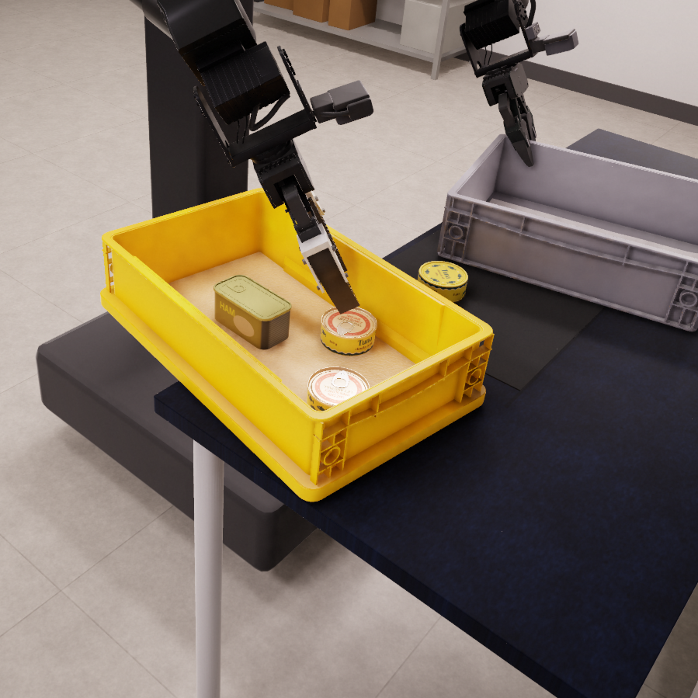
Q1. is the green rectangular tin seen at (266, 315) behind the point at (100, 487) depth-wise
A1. no

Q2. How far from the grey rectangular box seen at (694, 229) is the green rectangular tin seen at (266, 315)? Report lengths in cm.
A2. 79 cm

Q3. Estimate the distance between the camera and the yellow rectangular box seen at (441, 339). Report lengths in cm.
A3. 101 cm

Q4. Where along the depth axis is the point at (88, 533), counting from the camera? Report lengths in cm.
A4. 174 cm

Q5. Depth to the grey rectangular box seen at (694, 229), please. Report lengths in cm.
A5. 139 cm

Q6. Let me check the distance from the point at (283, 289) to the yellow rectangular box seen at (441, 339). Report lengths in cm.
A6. 27 cm

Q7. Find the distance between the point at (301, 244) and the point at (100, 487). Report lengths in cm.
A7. 115 cm

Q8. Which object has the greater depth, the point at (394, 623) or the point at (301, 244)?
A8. the point at (394, 623)

